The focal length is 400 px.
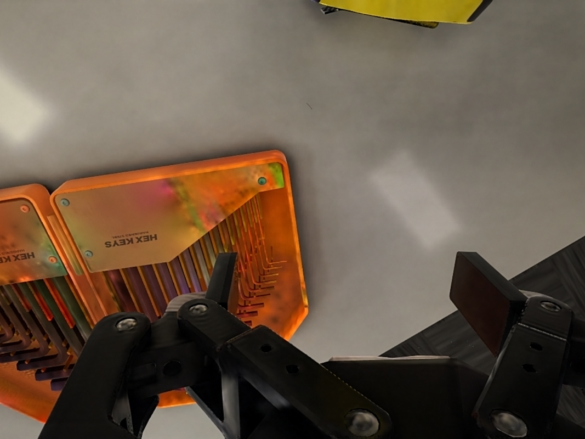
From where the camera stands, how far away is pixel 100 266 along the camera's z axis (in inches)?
9.29

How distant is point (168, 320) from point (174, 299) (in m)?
0.011

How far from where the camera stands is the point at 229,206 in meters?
0.223

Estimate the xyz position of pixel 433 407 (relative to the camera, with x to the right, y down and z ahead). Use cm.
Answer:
(2.9, 3.8, 8.2)

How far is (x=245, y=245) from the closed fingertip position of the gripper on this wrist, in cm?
8.5

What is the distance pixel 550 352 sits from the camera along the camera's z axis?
0.090m

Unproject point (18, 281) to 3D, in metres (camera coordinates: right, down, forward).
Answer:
(-0.166, 0.038, 0.237)

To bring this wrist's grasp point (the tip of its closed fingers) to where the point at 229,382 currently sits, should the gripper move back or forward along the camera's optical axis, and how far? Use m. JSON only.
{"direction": "back", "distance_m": 0.079}

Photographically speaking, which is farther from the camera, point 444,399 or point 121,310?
point 121,310

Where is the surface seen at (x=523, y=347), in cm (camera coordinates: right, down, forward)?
(5.2, 2.9, 9.1)

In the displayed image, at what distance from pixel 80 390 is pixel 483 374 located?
88 mm

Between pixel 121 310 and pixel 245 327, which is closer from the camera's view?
pixel 245 327

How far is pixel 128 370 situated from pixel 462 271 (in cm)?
12.0

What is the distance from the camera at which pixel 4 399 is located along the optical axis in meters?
0.290

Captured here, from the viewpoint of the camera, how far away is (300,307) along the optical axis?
0.277 meters

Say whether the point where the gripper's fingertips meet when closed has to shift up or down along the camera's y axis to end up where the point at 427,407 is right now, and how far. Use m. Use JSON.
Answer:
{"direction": "down", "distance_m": 0.021}

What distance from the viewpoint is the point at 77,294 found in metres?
0.249

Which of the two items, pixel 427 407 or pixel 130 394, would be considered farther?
pixel 130 394

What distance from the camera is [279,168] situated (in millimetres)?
214

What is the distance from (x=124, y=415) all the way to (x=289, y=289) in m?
0.194

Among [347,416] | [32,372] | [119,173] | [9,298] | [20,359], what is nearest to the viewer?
[347,416]

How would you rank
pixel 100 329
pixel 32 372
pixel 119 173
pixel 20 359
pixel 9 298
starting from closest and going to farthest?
pixel 100 329 → pixel 119 173 → pixel 9 298 → pixel 20 359 → pixel 32 372

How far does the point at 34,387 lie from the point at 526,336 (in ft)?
1.139

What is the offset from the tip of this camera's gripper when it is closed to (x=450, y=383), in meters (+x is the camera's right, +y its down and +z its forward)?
(0.014, 0.019, -0.082)

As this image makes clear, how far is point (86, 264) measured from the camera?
234 millimetres

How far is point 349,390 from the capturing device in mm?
77

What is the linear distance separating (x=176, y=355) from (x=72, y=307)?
186 mm
